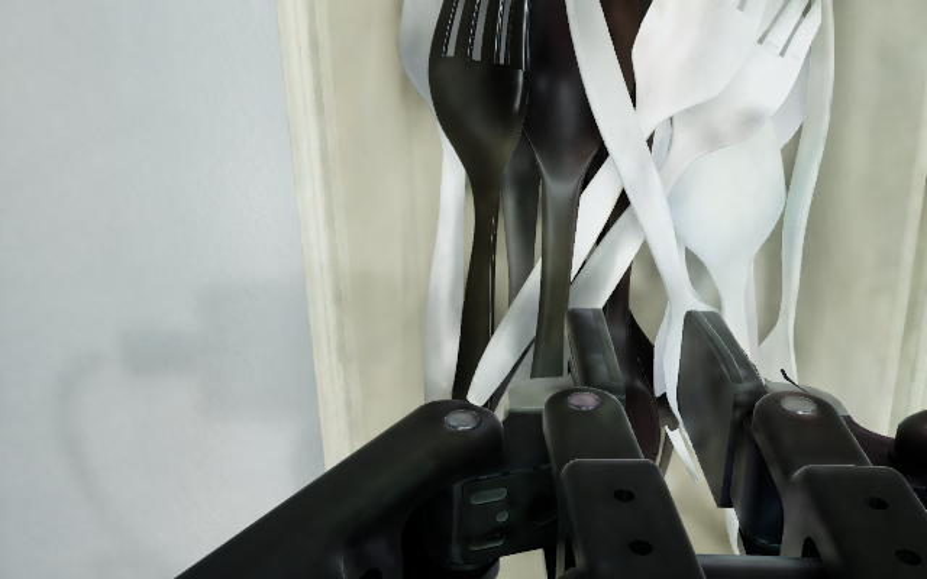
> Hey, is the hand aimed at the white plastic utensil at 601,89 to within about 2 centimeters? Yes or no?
No
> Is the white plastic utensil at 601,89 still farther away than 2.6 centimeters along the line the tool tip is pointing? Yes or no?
Yes
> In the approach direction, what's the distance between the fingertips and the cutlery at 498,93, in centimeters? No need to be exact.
6 centimeters or so.
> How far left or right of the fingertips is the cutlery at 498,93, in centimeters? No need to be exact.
Roughly 3 centimeters to the left.
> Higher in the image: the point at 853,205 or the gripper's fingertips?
In the image, the point at 853,205 appears higher than the gripper's fingertips.
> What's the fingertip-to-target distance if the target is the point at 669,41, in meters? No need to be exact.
Something like 0.09 meters.
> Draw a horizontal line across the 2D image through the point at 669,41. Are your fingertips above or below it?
In the 2D image, the fingertips are below the point at 669,41.
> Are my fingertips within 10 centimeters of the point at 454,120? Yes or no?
Yes
